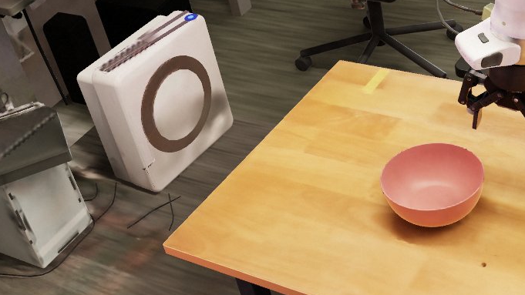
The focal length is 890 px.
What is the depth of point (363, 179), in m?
1.567
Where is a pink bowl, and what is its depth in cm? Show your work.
Pixel: (417, 178)
Edge pixels: (380, 184), (483, 184)
Size in pixels = 483 - 380 = 103 px
Real size: about 16.8 cm
Distance from the camera = focal length * real size / size in pixels = 890 * 16.8 / 103 = 145.2 cm
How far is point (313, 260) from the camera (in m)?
1.424
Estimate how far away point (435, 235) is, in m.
1.421
